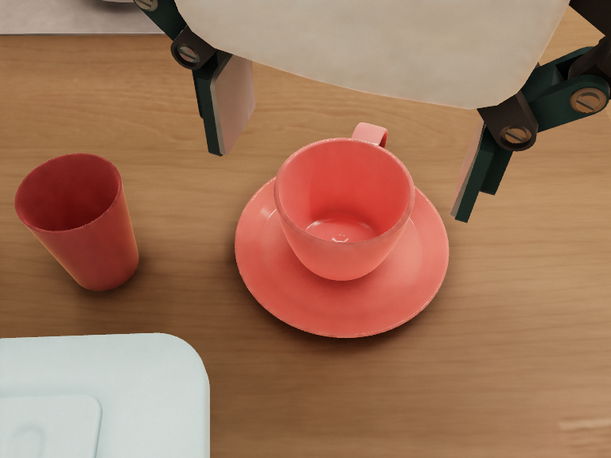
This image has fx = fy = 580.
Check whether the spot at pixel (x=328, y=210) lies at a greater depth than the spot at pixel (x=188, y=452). yes
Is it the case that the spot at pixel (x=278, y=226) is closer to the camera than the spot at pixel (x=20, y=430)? no
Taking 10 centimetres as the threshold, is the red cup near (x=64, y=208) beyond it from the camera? yes
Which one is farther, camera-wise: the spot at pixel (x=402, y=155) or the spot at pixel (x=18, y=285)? the spot at pixel (x=402, y=155)
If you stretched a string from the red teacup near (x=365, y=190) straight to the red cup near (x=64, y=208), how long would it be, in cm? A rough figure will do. ~14 centimetres
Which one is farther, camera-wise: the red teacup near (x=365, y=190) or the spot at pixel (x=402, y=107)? the spot at pixel (x=402, y=107)
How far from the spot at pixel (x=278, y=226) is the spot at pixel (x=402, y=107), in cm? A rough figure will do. ~11 centimetres
